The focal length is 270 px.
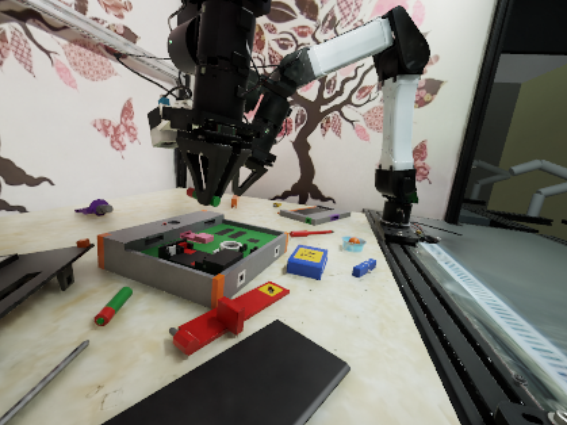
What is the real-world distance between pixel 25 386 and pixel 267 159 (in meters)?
0.410

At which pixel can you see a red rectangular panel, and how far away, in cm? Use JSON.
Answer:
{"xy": [213, 329], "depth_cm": 23.9}

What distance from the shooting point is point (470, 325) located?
30.1 cm

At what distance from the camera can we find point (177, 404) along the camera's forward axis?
168 millimetres

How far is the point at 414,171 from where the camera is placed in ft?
2.001

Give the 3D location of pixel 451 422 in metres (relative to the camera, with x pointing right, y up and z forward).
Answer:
(0.114, -0.143, 0.184)

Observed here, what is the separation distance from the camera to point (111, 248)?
318mm

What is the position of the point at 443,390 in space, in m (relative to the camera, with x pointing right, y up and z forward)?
(0.124, -0.139, 0.210)

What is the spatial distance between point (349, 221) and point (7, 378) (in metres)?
0.709

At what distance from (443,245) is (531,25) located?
33.89 inches

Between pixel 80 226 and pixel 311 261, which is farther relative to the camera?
pixel 80 226

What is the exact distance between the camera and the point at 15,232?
41.8cm

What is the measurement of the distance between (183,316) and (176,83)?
0.980m

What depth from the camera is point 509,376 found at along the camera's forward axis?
0.230 meters

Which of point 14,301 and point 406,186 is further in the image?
point 406,186

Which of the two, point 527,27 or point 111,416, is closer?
point 111,416

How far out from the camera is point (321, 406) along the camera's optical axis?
18.4 centimetres

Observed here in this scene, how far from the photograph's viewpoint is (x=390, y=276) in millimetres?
413

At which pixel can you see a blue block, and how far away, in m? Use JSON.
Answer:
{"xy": [299, 264], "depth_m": 0.374}
